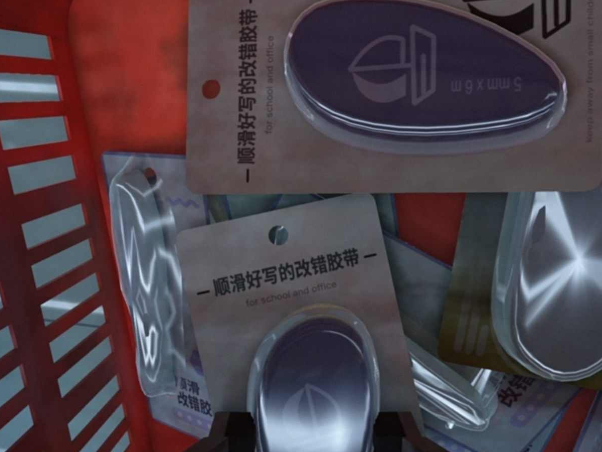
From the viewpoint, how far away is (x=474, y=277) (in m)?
0.175

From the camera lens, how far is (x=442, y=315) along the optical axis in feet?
0.603

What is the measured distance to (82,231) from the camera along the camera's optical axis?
196 millimetres

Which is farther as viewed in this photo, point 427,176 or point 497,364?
point 497,364

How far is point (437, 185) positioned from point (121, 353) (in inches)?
6.32

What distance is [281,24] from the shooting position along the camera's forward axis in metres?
0.163

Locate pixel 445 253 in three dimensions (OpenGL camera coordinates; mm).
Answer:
(57, -11, -190)

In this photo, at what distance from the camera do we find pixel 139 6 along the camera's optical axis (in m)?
0.177

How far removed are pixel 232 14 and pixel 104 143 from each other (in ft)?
0.246

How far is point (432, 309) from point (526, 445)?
0.240ft

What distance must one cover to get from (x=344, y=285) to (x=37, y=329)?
0.369 feet

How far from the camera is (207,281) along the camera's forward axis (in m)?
0.172

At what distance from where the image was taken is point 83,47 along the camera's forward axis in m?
0.185

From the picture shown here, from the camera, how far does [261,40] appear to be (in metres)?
0.164

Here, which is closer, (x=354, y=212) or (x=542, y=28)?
(x=542, y=28)

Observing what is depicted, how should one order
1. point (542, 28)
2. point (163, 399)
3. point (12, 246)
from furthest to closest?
point (163, 399), point (12, 246), point (542, 28)

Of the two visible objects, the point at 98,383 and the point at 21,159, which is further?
the point at 98,383

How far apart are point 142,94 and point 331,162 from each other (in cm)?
8.3

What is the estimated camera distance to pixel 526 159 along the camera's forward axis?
0.470 ft

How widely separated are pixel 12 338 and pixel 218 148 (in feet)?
0.317

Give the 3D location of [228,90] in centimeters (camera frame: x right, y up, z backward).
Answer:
(-2.5, 4.6, -16.7)

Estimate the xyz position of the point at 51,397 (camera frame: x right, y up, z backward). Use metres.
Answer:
(-0.094, -0.065, -0.181)

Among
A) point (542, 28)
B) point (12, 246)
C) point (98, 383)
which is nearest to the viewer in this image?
point (542, 28)
